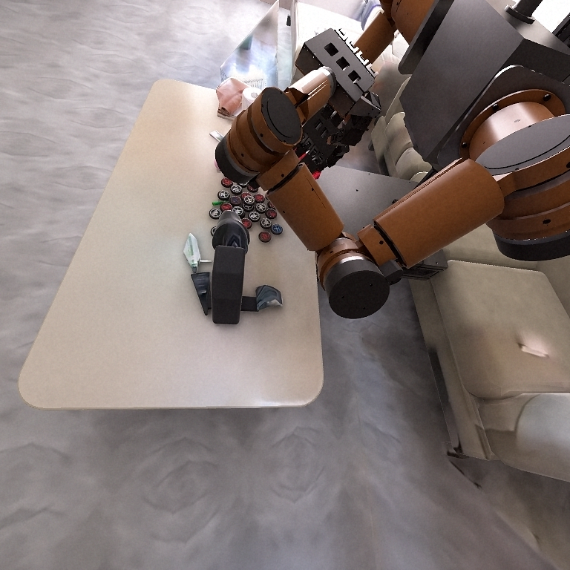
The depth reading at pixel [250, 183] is 44.0 centimetres.
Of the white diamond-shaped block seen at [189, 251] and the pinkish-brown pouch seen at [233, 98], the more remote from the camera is the pinkish-brown pouch.
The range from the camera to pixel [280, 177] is 36.9 centimetres.
